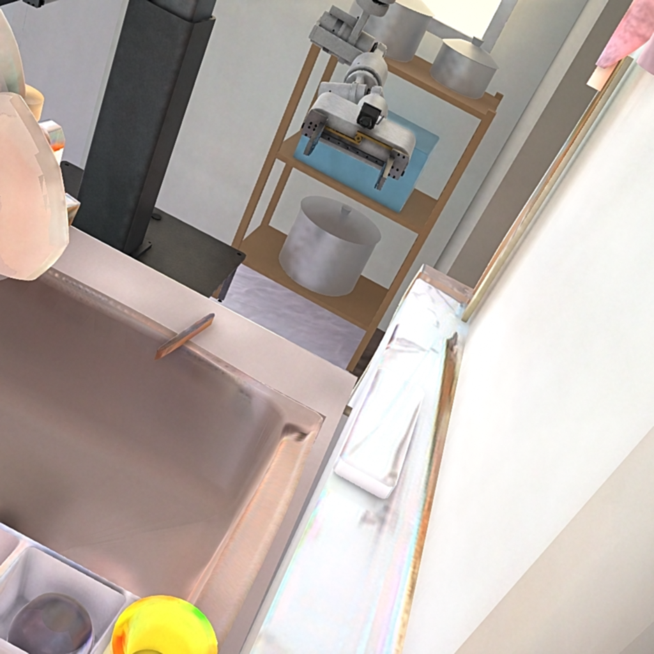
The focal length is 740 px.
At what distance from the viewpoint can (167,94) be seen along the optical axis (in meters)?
1.528

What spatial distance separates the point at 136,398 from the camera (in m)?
0.823

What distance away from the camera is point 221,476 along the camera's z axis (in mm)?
838

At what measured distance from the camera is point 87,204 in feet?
5.528

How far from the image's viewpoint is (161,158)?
1.666 m

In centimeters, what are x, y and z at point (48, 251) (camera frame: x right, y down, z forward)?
(-18.5, -5.0, 49.4)

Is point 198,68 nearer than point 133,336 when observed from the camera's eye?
No

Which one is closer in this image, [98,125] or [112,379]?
[112,379]

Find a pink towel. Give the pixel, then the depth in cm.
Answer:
(626, 34), 71.2 cm

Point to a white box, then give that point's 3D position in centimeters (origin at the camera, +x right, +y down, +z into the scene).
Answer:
[370,463], at (3.7, 11.7, 63.8)

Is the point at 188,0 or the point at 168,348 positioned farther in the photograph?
the point at 188,0

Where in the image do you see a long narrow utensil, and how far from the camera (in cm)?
(167, 347), 75.5 cm

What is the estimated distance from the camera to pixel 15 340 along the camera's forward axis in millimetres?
826

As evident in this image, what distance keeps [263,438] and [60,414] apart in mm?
242

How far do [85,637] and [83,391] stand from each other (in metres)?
0.417

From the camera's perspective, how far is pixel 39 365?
32.74 inches

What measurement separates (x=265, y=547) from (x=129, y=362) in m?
0.290

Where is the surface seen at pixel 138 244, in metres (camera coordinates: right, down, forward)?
(-0.461, -0.201, 1.823)

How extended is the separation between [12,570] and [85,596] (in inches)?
1.93

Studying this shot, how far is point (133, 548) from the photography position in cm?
77.0
